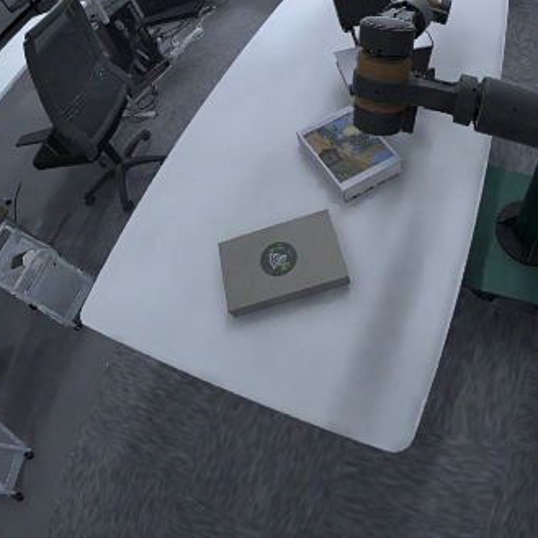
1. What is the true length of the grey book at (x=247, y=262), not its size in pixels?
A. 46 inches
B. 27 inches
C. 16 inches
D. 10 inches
D. 10 inches
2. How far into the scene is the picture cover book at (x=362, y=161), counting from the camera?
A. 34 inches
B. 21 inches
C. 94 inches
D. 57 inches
A. 34 inches
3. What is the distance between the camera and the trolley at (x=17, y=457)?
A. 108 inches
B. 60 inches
B. 60 inches
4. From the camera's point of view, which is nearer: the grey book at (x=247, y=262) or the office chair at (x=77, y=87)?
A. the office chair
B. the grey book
B. the grey book
